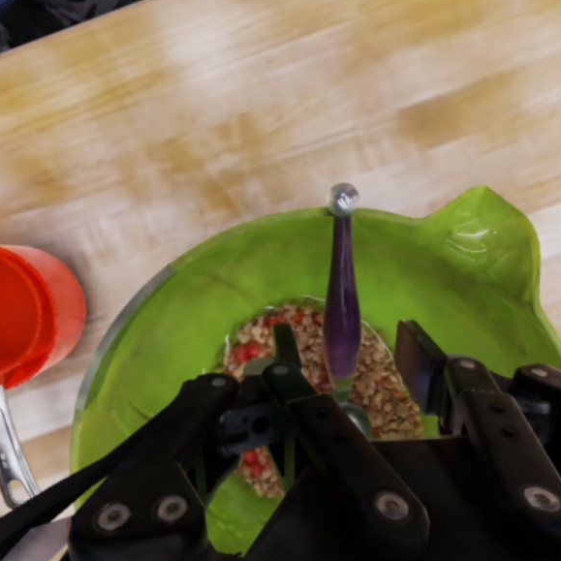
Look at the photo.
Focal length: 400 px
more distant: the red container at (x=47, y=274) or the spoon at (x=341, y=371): red container
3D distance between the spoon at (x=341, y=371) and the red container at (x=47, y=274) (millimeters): 149
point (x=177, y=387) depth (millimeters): 203
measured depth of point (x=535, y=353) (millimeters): 155
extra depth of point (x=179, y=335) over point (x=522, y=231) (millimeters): 45
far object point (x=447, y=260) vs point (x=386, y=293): point (x=386, y=293)
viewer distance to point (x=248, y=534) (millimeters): 204
